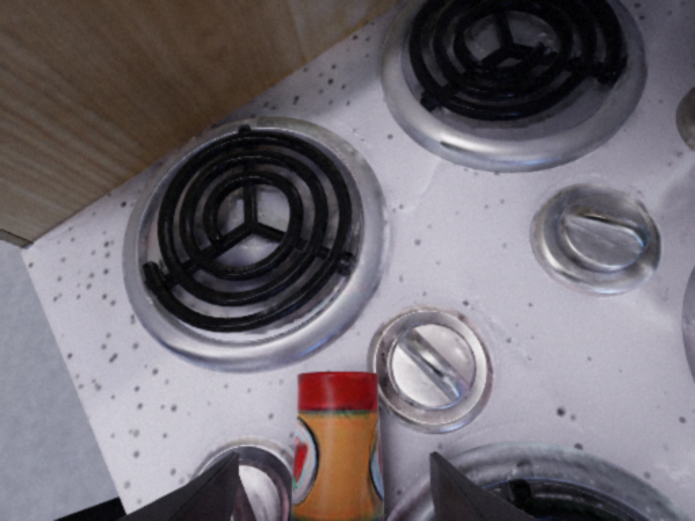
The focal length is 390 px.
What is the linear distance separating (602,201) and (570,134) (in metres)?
0.036

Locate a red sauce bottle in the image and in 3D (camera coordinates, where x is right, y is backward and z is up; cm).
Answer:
[337,483], at (-0.3, -13.0, -7.4)

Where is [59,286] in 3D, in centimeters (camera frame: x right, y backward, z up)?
(-15.3, -20.6, -1.4)

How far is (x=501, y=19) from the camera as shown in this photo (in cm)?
21.2

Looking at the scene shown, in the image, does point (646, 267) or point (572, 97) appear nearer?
point (646, 267)

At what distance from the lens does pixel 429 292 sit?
180mm

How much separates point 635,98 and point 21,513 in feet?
3.642

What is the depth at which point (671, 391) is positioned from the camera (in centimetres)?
15.5

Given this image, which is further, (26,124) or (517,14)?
(517,14)

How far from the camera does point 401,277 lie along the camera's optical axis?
0.605 feet

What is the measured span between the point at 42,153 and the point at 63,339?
0.298 ft

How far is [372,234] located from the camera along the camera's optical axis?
0.595 ft

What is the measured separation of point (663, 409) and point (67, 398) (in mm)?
998

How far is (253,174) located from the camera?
191 mm

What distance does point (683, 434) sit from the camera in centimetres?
15.0

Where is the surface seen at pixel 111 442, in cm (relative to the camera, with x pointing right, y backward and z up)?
(-10.7, -17.6, -8.3)

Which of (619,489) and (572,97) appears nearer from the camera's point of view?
(619,489)

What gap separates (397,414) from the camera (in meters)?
0.159
